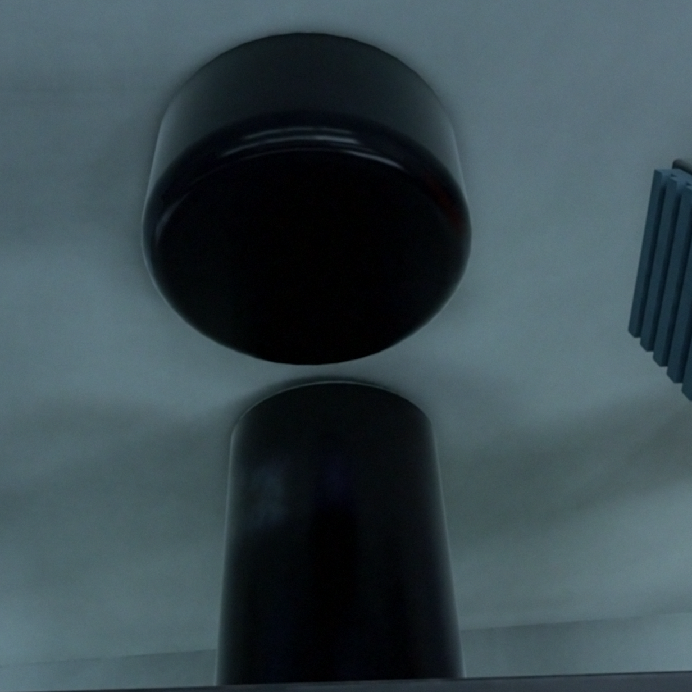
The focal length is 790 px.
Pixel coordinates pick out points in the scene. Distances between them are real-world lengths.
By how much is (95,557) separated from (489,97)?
219 mm

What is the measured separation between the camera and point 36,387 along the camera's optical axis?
206 millimetres

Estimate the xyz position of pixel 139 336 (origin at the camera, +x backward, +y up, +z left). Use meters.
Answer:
(-0.192, 0.002, 0.050)

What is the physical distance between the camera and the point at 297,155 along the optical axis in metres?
0.118

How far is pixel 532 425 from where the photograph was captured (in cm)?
22.8

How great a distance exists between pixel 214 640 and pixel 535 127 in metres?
0.282

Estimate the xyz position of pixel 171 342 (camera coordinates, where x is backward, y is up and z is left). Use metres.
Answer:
(-0.194, 0.001, 0.043)

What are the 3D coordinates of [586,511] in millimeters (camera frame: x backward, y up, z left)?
(-270, -57, -82)

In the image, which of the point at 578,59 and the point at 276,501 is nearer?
the point at 578,59

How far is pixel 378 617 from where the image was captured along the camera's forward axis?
0.539 ft

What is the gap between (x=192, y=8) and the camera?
0.129 meters

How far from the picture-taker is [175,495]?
0.252 metres

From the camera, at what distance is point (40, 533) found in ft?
0.880

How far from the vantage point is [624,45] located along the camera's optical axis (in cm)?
13.7

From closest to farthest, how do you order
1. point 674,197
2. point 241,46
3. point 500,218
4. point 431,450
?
1. point 674,197
2. point 241,46
3. point 500,218
4. point 431,450

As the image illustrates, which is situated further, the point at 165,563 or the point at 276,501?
the point at 165,563

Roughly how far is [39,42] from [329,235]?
2.33 inches

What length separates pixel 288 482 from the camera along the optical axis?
0.186 m

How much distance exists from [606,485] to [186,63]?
0.189m

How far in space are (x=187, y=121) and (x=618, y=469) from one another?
181mm

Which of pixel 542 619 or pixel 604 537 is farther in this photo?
pixel 542 619

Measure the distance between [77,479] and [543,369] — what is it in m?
0.143

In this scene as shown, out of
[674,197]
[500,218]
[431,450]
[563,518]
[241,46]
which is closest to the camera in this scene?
[674,197]
